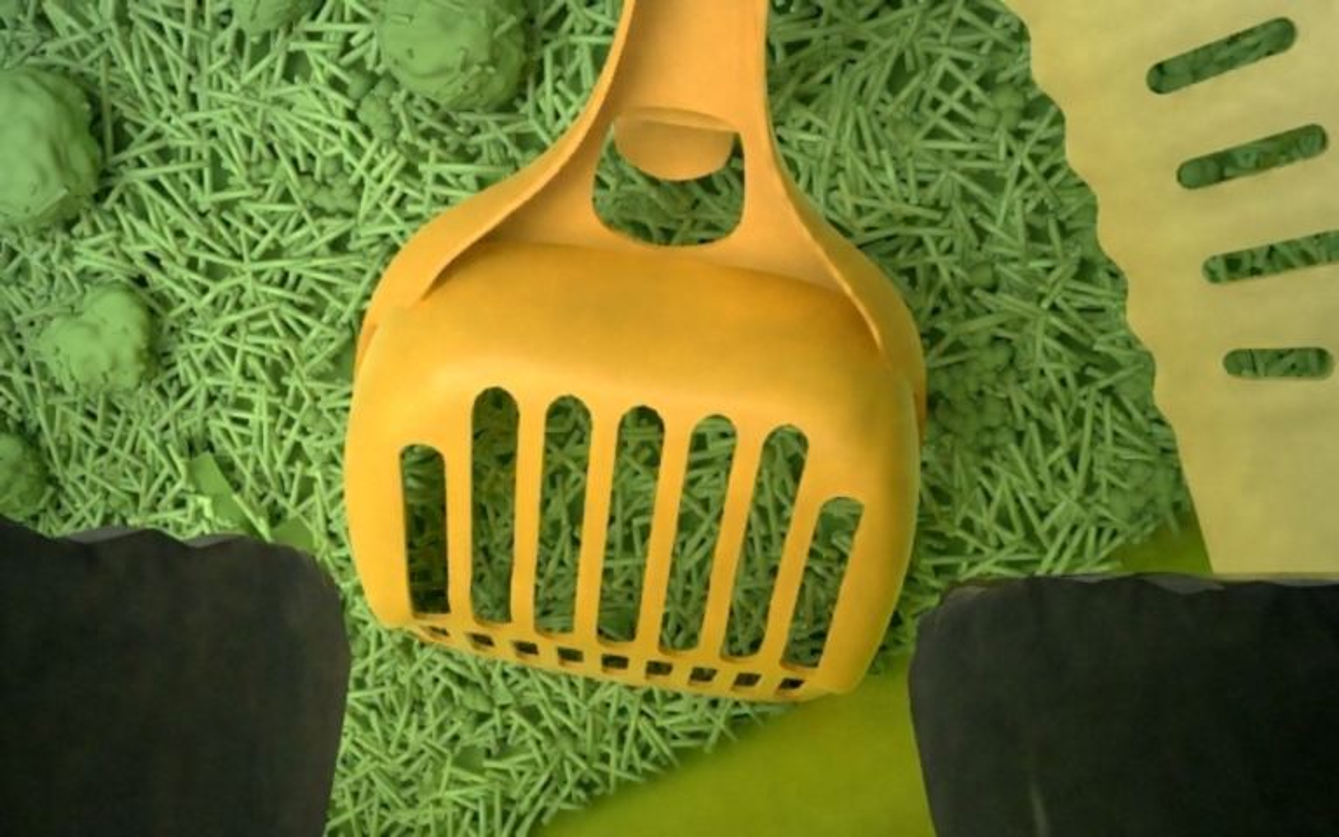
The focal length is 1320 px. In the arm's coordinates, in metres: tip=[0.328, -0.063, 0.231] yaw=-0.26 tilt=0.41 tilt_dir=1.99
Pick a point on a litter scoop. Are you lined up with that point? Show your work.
Litter scoop: at (579, 316)
Where the gripper would land: (889, 228)
Error right in the picture: about -0.040 m
Error up in the picture: about -0.008 m
Picture right, in the arm's axes = (cos(yaw), sin(yaw)) = (cos(-0.26), sin(-0.26)) = (0.966, -0.257)
Picture up, in the arm's axes = (-sin(yaw), cos(yaw)) = (0.257, 0.966)
Move = error right * picture right + error up * picture up = -0.040 * (0.966, -0.257) + (-0.008) * (0.257, 0.966) = (-0.041, 0.003) m
Goal = tip + move = (0.328, -0.063) + (-0.041, 0.003) = (0.287, -0.060) m
Distance to move = sqrt((-0.041)^2 + 0.003^2) = 0.041 m
Lined up (within 0.02 m)? 0.041 >= 0.02, so no
